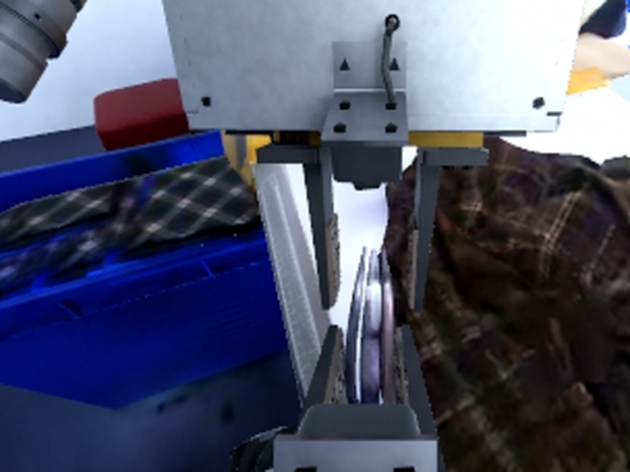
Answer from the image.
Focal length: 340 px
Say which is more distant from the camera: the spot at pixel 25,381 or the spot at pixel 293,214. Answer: The spot at pixel 25,381
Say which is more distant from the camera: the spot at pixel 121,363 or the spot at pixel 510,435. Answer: The spot at pixel 121,363
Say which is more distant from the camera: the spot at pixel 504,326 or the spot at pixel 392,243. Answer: The spot at pixel 392,243
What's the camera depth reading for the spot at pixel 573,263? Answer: Roughly 254 mm
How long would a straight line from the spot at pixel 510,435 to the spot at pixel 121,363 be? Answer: Roughly 892 mm
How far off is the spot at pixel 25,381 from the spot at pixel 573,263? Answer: Roughly 1021 mm
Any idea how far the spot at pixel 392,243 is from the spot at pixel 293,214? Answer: Roughly 116 mm
